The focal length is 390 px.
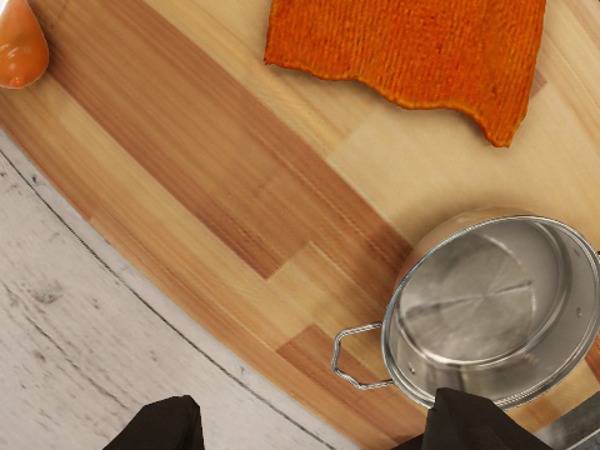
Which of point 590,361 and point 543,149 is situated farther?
point 590,361

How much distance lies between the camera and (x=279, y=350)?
192mm

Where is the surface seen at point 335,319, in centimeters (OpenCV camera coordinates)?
(1.7, 4.4, 17.9)

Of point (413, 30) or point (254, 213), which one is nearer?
point (413, 30)

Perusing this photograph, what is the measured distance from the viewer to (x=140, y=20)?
141mm

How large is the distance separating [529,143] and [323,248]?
9.8 cm

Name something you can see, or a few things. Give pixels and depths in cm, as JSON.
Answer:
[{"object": "silver metal pot", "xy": [519, 335], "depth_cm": 16.6}, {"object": "carrot", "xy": [16, 29], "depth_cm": 12.6}, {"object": "orange cloth", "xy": [366, 5], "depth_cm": 11.9}]

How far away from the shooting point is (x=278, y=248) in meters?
0.170

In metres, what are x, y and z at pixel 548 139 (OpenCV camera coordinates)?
(0.101, -0.034, 0.133)

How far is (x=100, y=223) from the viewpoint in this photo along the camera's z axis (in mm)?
182

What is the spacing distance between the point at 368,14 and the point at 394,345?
13.0 centimetres

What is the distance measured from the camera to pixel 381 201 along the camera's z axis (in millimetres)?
155

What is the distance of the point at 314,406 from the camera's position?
0.204 meters

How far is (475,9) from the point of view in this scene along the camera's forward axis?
109 millimetres

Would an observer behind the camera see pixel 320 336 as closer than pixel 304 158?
No

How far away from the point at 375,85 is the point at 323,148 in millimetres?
33

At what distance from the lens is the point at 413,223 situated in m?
0.156

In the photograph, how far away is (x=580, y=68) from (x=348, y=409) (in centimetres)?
20.4
